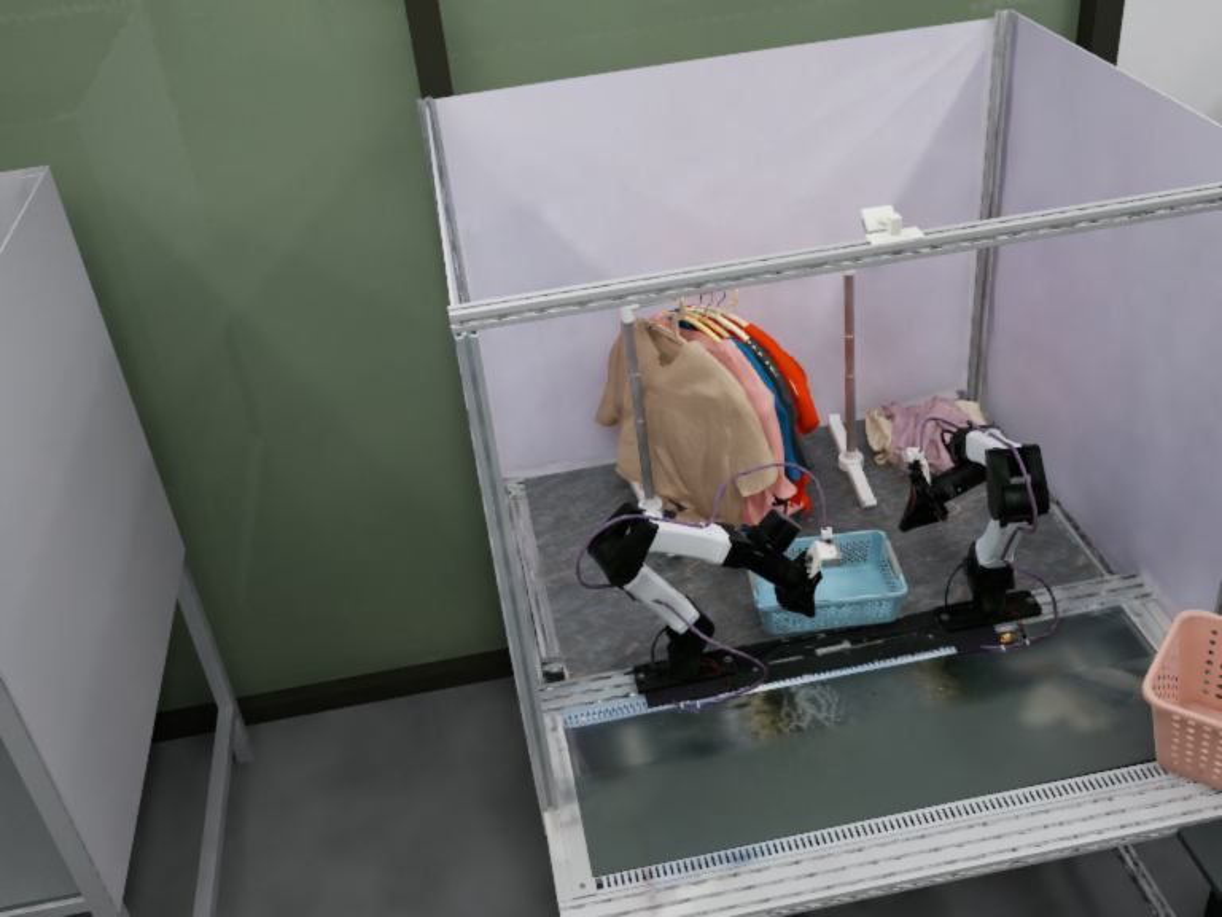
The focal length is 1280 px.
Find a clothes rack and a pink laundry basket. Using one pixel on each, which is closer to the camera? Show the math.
Clothes rack: at (839, 433), depth ≈ 310.6 cm
Pink laundry basket: at (1192, 758), depth ≈ 213.6 cm
Comparison: 213.6 < 310.6
Answer: pink laundry basket
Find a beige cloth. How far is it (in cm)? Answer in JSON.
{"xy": [875, 419], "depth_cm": 308.2}
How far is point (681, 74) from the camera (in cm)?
268.0
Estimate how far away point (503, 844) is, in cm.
315.2
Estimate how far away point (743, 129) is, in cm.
277.3
